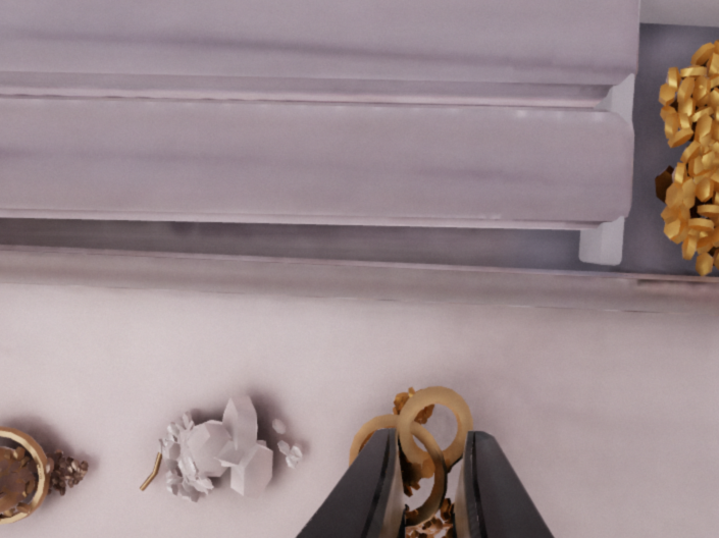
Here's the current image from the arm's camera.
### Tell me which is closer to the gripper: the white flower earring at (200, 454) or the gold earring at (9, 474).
white flower earring

